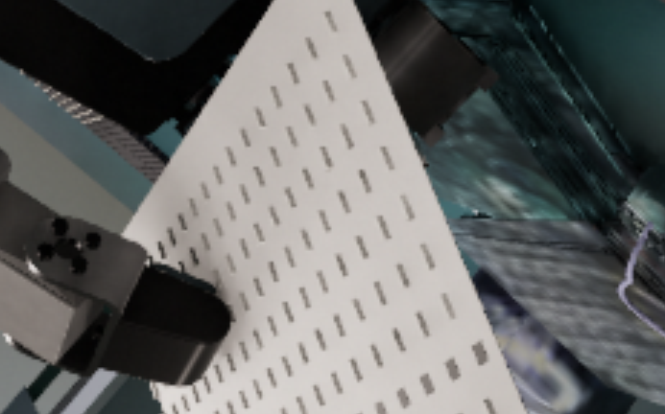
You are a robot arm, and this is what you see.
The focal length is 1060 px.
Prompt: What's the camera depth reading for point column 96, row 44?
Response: 12.2 in

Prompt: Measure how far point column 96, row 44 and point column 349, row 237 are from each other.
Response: 5.1 in

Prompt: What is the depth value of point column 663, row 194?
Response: 21.3 in

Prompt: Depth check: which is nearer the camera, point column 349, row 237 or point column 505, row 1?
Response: point column 349, row 237

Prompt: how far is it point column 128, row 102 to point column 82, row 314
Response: 3.5 in

